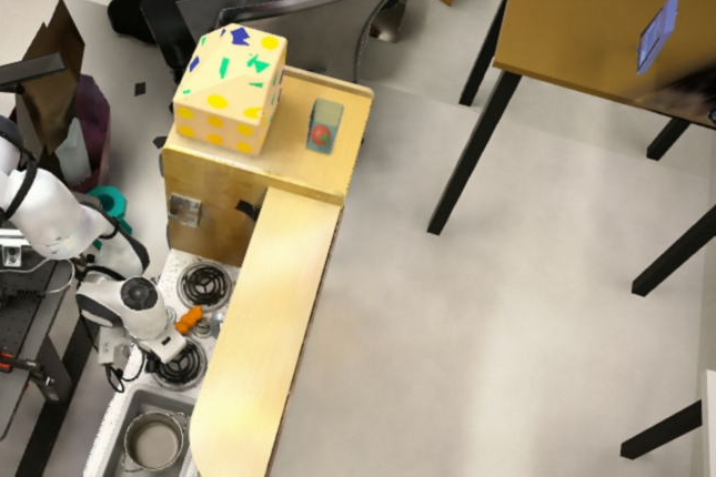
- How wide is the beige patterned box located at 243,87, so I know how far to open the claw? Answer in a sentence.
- It measures about 0.7 feet.
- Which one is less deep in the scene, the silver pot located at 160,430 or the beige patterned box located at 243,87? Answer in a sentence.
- The beige patterned box is closer to the camera.
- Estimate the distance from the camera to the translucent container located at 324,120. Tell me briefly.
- Maybe 5.6 feet.
